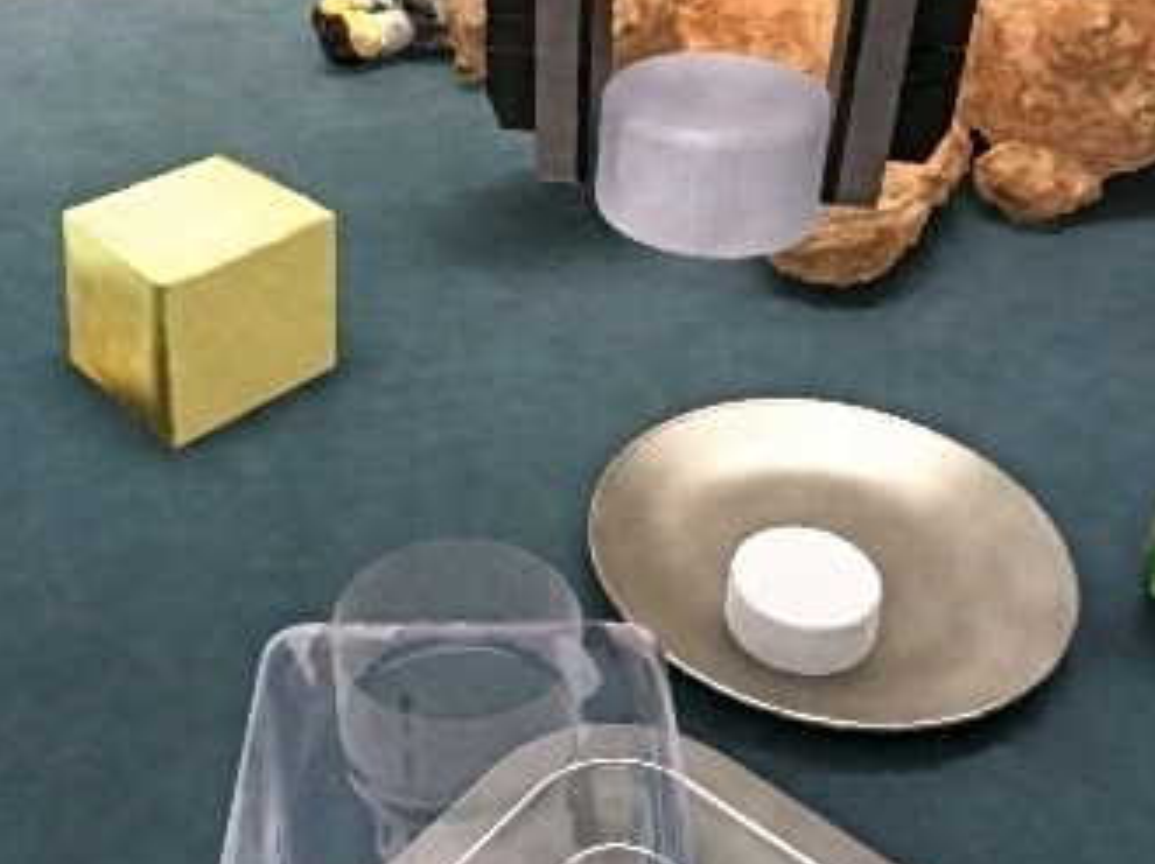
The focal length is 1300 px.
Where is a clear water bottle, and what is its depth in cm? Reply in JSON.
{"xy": [477, 806], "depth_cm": 11.9}
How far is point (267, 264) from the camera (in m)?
0.421
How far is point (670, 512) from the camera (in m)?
0.390
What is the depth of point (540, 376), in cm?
45.8
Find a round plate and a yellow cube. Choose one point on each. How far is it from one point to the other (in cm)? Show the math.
Round plate: pixel (820, 466), depth ≈ 40.9 cm
Yellow cube: pixel (145, 274), depth ≈ 40.1 cm
Offset across the image ≈ 21.9 cm
Depth offset = 40.9 - 40.1 = 0.8 cm
Straight-line distance = sqrt(offset across the image^2 + depth offset^2) = sqrt(21.9^2 + 0.8^2) = 21.9 cm
